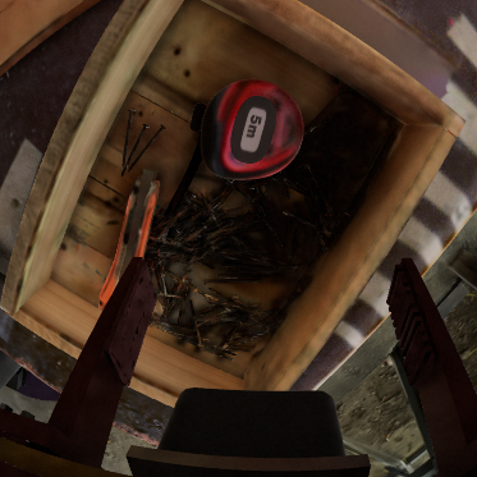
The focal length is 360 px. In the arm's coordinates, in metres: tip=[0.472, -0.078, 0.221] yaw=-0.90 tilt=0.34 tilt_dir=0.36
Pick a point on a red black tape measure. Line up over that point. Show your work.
Red black tape measure: pixel (248, 142)
Spot straight below the gripper: (255, 194)
Gap right in the image ≈ -0.005 m
Gap up in the image ≈ 0.045 m
Image right, in the arm's axes = (cos(yaw), sin(yaw)) = (cos(-0.90), sin(-0.90)) = (0.622, -0.783)
Image up, in the arm's axes = (-sin(yaw), cos(yaw)) = (0.783, 0.622)
Move = gap right * image right + gap up * image up = -0.005 * (0.622, -0.783) + 0.045 * (0.783, 0.622) = (0.032, 0.032) m
Goal = tip + move = (0.472, -0.078) + (0.032, 0.032) = (0.504, -0.046) m
Distance to move = sqrt(0.032^2 + 0.032^2) = 0.045 m
Lined up already (within 0.02 m)? 0.045 >= 0.02, so no
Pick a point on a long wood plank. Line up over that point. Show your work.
Long wood plank: pixel (31, 7)
Spot straight below the gripper: (255, 194)
Gap right in the image ≈ -0.214 m
Gap up in the image ≈ 0.185 m
Image right, in the arm's axes = (cos(yaw), sin(yaw)) = (cos(-0.90), sin(-0.90)) = (0.622, -0.783)
Image up, in the arm's axes = (-sin(yaw), cos(yaw)) = (0.783, 0.622)
Move = gap right * image right + gap up * image up = -0.214 * (0.622, -0.783) + 0.185 * (0.783, 0.622) = (0.012, 0.283) m
Goal = tip + move = (0.472, -0.078) + (0.012, 0.283) = (0.484, 0.205) m
Distance to move = sqrt(0.012^2 + 0.283^2) = 0.283 m
Lined up already (within 0.02 m)? 0.283 >= 0.02, so no
